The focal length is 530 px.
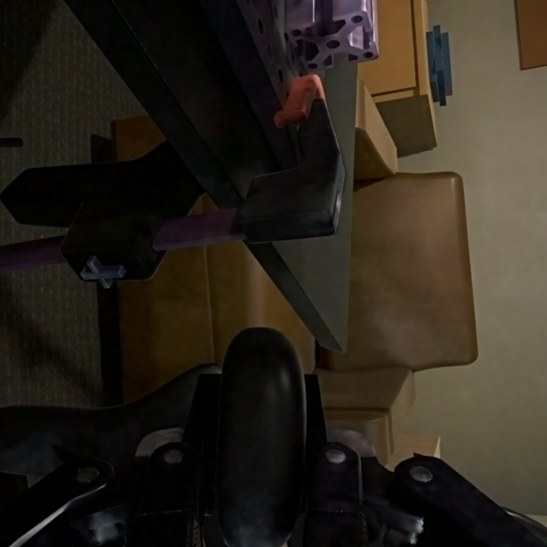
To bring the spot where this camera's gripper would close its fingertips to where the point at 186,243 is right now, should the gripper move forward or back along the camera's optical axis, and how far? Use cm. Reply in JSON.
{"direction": "forward", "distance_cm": 4.8}

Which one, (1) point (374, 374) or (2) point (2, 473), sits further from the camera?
(1) point (374, 374)

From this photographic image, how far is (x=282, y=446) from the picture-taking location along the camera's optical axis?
12.2 cm

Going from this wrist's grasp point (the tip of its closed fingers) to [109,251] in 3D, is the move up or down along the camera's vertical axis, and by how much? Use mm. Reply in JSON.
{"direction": "up", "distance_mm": 49}

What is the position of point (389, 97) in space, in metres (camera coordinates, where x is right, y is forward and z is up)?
(0.424, 1.931, 0.639)

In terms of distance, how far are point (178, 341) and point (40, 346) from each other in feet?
0.913

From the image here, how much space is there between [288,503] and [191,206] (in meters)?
0.161

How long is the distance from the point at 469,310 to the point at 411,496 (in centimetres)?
154.5

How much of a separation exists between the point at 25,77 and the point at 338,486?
1.204m

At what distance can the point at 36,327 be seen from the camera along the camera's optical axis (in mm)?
1078

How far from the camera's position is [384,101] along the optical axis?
6.361ft

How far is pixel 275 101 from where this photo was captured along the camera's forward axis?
0.742 feet

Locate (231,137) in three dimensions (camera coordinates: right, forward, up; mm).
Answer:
(-17, 210, 54)

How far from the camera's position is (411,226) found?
154.5 centimetres

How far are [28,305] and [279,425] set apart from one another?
3.477ft

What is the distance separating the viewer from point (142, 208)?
0.746 feet

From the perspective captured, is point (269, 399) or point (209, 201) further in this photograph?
point (209, 201)

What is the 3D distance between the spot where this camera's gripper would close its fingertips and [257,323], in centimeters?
95.3

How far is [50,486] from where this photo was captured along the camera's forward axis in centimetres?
11.3

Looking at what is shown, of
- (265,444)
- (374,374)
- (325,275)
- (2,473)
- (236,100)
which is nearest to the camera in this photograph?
(265,444)

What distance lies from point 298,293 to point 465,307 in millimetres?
1377

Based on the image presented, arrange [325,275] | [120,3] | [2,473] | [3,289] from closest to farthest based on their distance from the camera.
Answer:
[120,3]
[325,275]
[2,473]
[3,289]

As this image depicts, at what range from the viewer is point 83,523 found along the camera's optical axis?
0.114 m

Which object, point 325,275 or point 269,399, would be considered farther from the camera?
point 325,275

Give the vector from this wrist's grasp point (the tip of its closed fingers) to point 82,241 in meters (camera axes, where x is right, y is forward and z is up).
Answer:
(-0.075, 0.053, 0.054)

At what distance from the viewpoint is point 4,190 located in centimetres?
28.2

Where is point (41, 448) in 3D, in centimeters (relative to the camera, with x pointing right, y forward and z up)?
(-16.1, 36.7, -12.1)
